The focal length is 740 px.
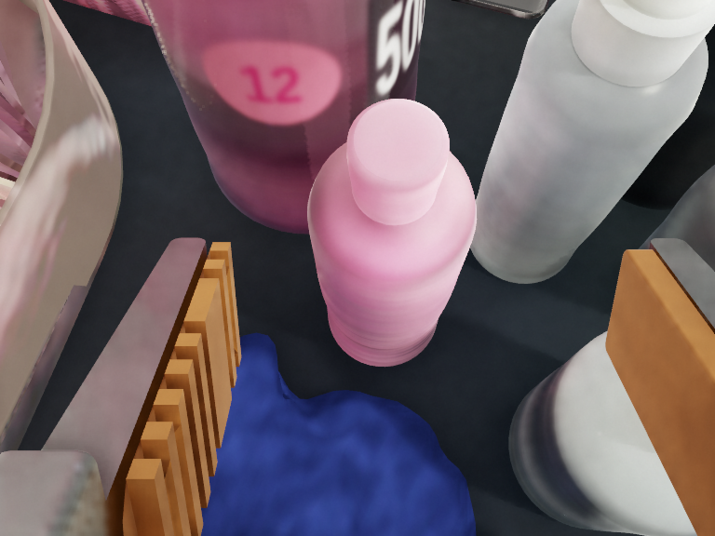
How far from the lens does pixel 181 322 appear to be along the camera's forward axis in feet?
0.238

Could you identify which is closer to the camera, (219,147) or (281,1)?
(281,1)

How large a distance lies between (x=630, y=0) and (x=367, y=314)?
81 mm

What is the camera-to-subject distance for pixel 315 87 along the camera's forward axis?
0.156 metres

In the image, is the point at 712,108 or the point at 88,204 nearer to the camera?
the point at 712,108

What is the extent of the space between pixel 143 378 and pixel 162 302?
1.2cm

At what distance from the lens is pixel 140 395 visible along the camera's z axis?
0.199 ft

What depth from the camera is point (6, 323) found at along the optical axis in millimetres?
191

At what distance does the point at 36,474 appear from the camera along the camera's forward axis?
0.154 feet

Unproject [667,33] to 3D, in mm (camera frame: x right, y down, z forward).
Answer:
(50, -38, 120)

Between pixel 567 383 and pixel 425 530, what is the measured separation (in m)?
0.058

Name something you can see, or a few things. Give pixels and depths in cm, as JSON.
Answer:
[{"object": "translucent bottle", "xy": [555, 203], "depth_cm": 17.1}]

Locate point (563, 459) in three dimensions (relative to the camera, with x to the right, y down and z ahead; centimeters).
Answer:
(4.3, 4.0, 15.5)

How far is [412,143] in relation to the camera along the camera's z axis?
0.403 feet

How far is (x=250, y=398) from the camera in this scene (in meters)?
0.207

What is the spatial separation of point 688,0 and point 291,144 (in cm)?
9.2

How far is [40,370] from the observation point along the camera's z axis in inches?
8.48

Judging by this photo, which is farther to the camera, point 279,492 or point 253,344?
point 253,344
